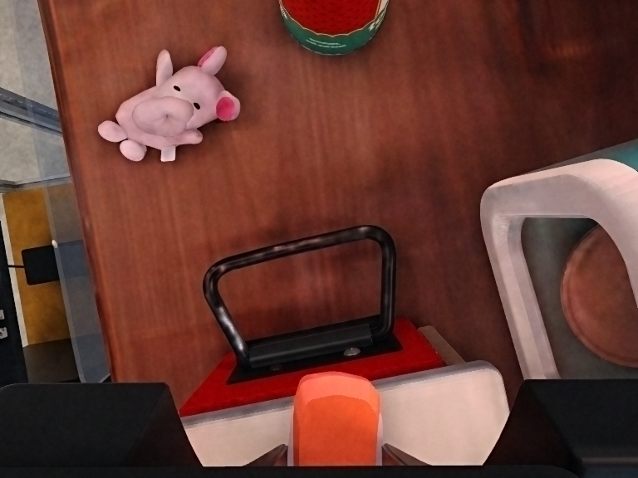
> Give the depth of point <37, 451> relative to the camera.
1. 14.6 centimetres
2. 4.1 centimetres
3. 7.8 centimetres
2
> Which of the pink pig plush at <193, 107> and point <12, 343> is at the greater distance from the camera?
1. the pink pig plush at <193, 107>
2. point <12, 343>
2
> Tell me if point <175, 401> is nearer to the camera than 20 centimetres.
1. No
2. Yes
1
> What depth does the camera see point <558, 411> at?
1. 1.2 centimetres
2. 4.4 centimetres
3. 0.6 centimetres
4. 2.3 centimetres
2
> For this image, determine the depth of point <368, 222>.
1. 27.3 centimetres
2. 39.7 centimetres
1
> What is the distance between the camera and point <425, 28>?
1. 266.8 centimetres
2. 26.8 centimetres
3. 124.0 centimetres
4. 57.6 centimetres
2
